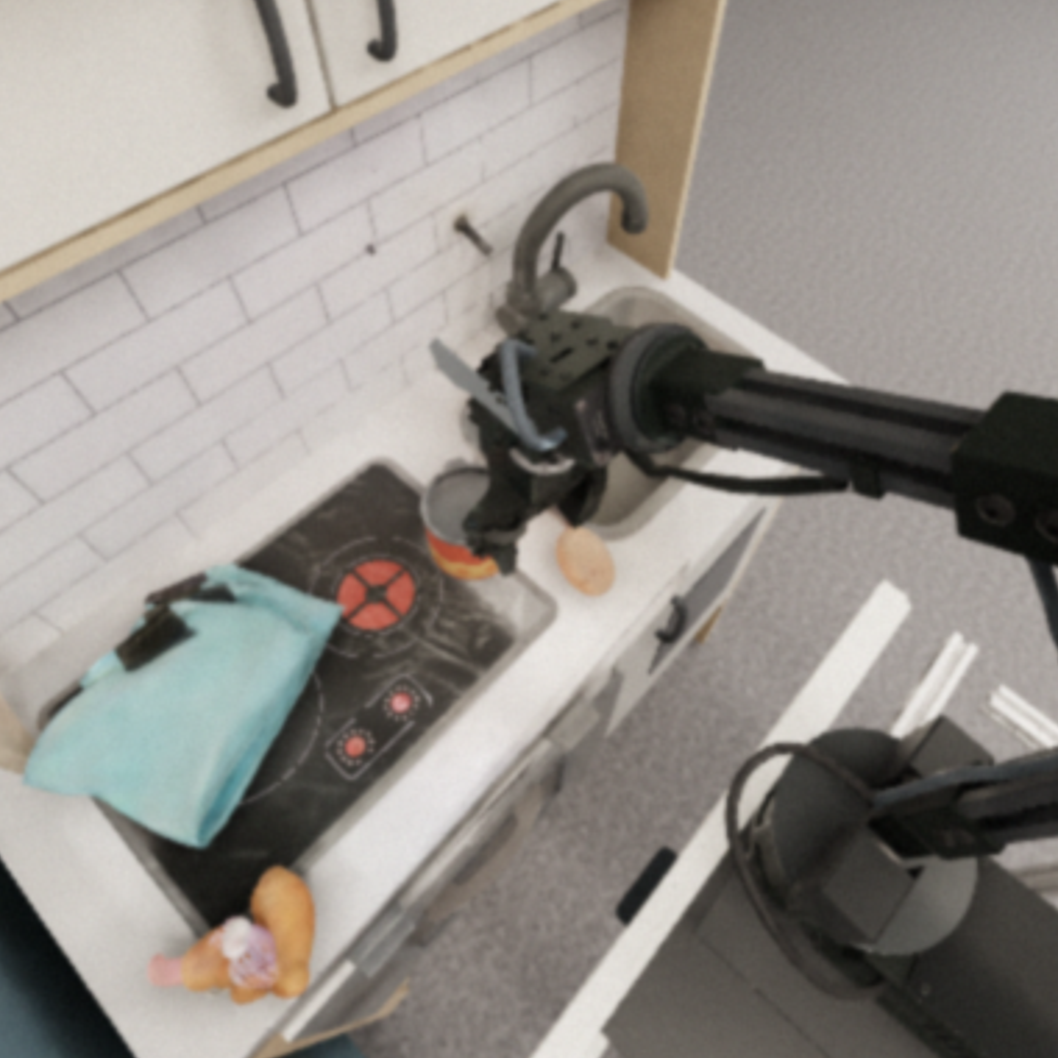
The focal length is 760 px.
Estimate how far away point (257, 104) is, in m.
0.321
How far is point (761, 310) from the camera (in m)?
1.618
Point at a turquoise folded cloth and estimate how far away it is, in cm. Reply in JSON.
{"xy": [193, 739], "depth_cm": 45.8}
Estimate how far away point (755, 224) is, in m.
1.767
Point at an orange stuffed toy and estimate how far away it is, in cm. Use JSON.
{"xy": [282, 903], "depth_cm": 41.0}
